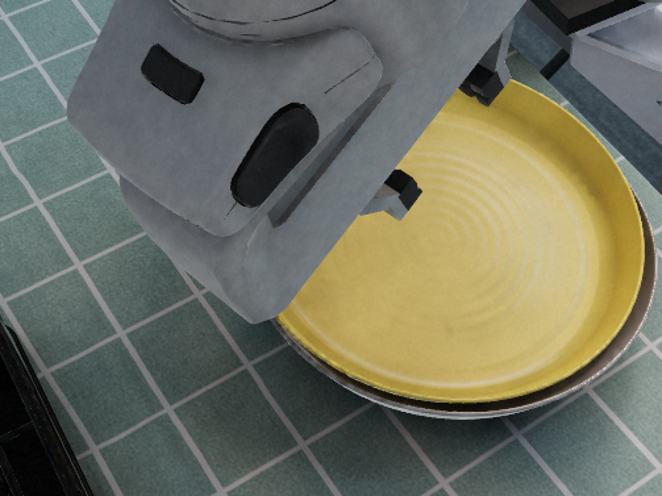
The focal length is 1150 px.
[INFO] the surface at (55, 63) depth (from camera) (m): 0.666
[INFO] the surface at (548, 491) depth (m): 0.491
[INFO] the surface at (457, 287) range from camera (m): 0.522
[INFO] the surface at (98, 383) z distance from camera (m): 0.534
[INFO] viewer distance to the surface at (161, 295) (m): 0.563
